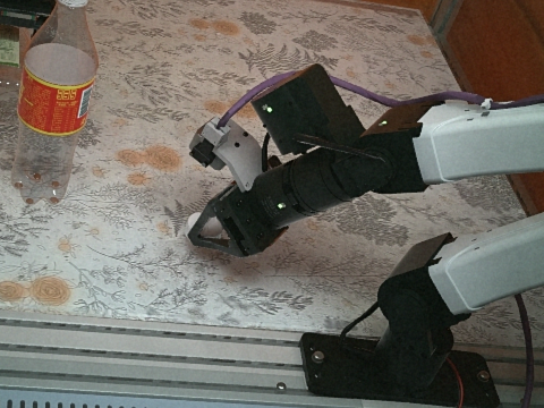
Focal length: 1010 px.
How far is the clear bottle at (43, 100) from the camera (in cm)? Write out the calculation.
Real span ≈ 7.0 cm
Edge pixels: (19, 97), (89, 106)
Span in the image = sqrt((89 - 19)^2 + (106 - 97)^2) = 71 px
Depth = focal length * real span / span in the image = 1010 * 7.0 / 71 = 99.6 cm
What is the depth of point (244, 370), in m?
0.963
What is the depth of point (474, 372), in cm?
102.1
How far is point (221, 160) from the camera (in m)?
0.991
